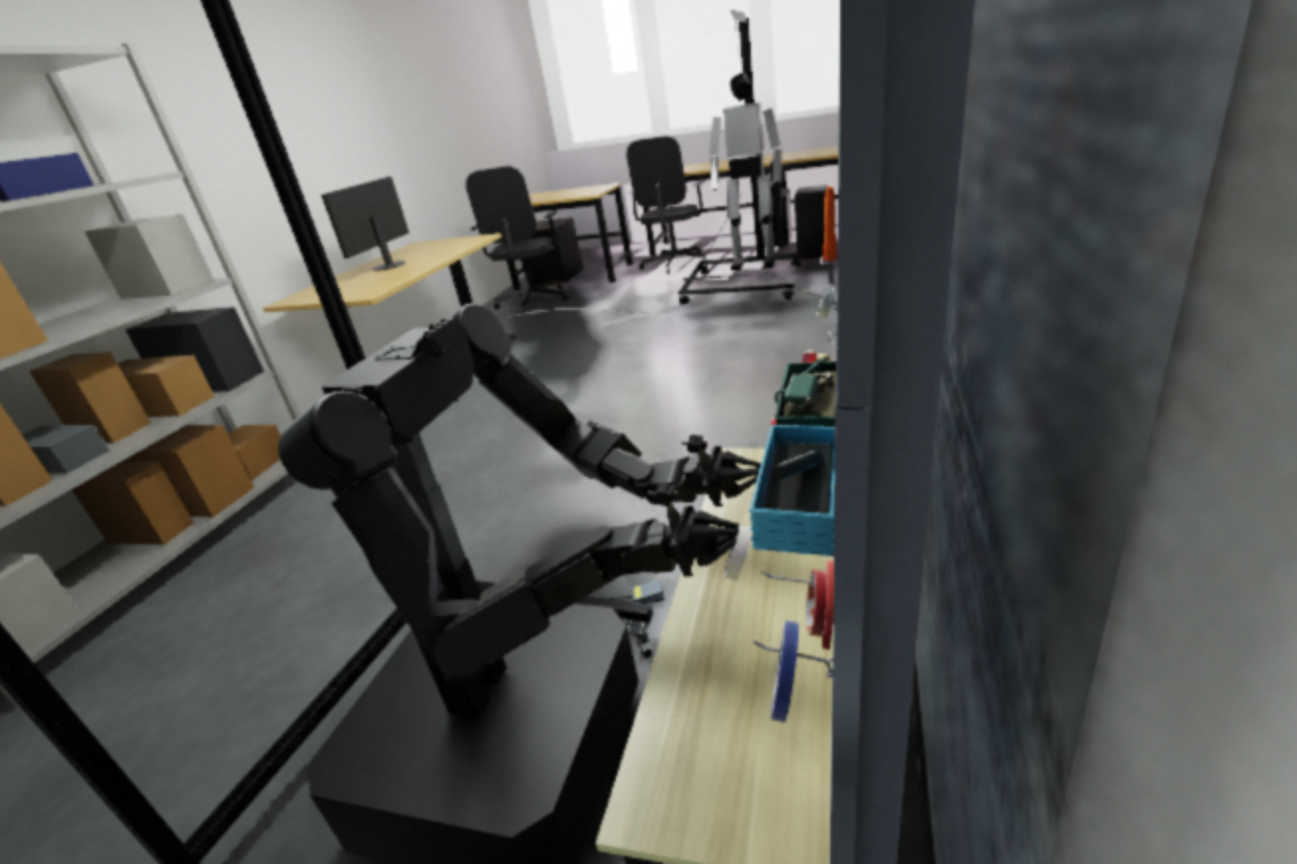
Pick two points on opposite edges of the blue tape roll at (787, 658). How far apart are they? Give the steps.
Physical span: about 10.8 cm
Endpoints: (777, 720), (794, 621)
Span in the image = sqrt((794 - 777)^2 + (720 - 621)^2) = 100 px
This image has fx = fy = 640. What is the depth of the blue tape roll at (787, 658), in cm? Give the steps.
Depth = focal length * physical span / span in the image = 640 * 10.8 / 100 = 69.1 cm
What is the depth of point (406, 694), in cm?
156.6
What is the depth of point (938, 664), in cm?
116.6
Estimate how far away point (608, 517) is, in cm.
252.4
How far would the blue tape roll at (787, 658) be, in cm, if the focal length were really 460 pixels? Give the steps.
Depth = focal length * physical span / span in the image = 460 * 10.8 / 100 = 49.7 cm
